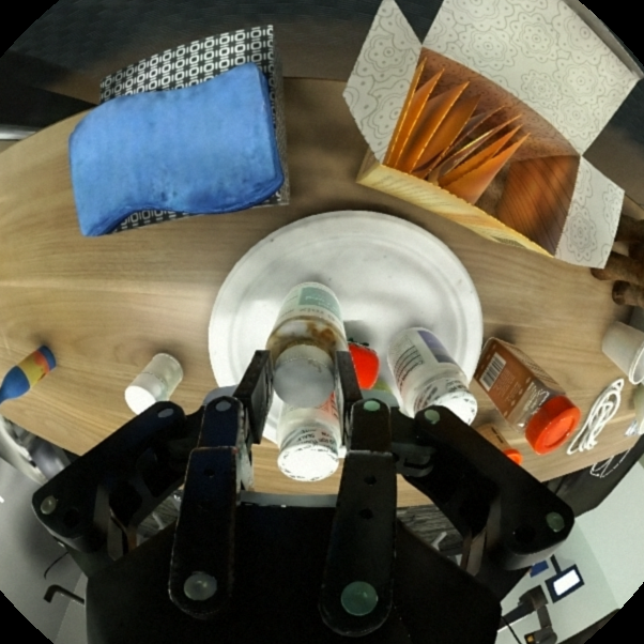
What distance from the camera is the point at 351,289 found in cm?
20.8

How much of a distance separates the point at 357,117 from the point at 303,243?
10.0 centimetres

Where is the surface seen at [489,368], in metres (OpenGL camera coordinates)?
(0.142, -0.039, -0.213)

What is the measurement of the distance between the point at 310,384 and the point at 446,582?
0.297 feet

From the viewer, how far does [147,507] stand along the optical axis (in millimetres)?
63

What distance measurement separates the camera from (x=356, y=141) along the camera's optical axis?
0.168 metres

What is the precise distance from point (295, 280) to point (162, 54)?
0.180m

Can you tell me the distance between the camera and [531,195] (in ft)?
0.469

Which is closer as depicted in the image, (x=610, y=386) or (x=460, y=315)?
(x=460, y=315)

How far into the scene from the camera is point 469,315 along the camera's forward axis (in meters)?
0.196

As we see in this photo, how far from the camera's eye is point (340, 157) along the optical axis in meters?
0.173

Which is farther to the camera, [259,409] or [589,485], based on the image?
[589,485]

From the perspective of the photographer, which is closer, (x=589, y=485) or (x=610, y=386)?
(x=610, y=386)

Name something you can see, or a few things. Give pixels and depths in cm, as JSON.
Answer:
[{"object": "blue sponge", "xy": [174, 157], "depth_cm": 10.1}, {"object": "white bottle", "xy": [413, 356], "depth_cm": 18.6}, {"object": "orange lid spice jar", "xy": [524, 395], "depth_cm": 16.4}, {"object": "small white jar", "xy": [159, 362], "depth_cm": 21.7}]

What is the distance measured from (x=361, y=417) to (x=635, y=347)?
34.8 cm

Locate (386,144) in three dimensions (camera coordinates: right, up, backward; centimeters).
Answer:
(2.7, 7.3, -10.1)

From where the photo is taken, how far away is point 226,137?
0.099 m

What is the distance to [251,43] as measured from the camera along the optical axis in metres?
0.094
